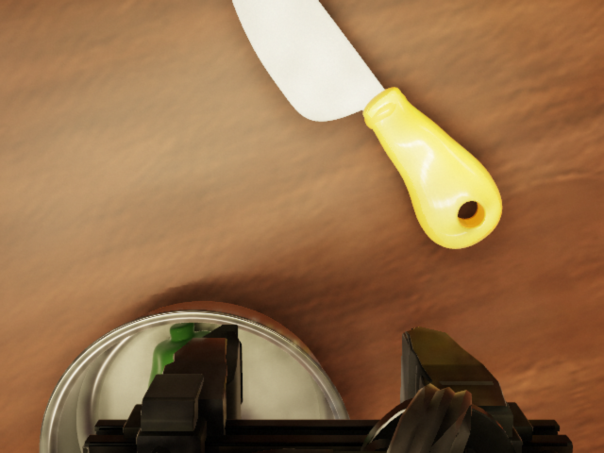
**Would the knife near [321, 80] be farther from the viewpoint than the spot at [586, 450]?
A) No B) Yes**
A)

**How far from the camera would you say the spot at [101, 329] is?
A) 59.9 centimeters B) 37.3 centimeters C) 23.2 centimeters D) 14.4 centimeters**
C)

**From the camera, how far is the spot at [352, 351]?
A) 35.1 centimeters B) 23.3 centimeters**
B)

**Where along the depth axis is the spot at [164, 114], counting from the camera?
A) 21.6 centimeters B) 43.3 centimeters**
A)

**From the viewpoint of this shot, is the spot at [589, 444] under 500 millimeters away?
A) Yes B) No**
A)

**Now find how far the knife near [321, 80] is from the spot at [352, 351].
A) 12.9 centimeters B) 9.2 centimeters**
B)

